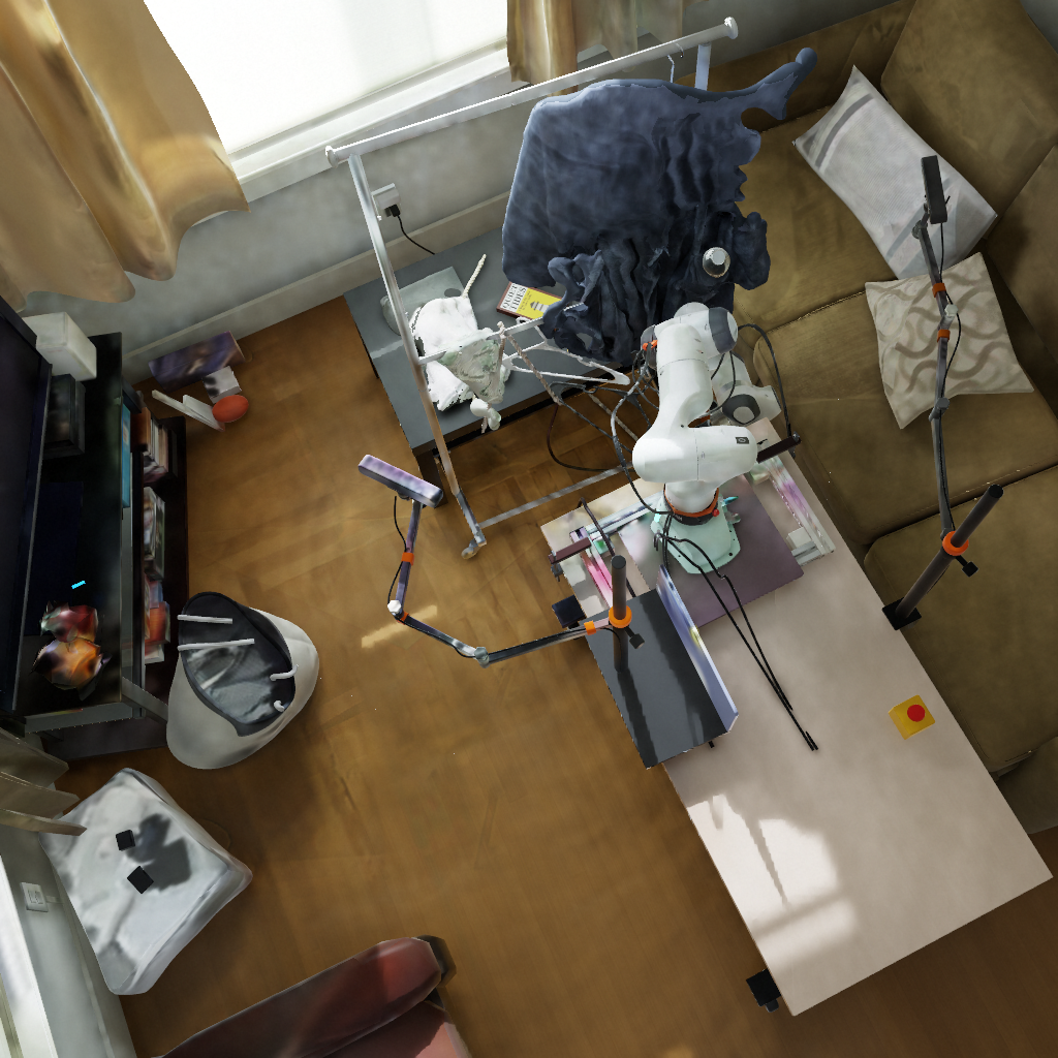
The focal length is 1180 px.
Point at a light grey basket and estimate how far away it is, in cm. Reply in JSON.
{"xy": [227, 717], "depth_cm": 311.1}
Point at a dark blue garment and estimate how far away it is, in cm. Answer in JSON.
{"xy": [624, 198], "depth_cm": 250.5}
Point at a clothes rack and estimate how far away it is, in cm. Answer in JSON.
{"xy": [684, 43], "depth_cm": 220.6}
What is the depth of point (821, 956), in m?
2.45
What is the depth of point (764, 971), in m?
3.01
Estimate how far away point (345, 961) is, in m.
2.72
